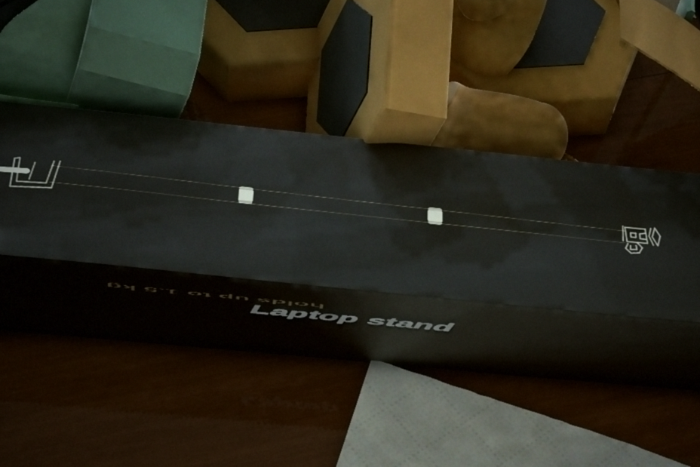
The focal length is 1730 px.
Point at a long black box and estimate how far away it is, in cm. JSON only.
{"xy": [291, 219], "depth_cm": 76.7}
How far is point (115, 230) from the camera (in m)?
0.75
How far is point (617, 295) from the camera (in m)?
0.77
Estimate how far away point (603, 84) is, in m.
0.88
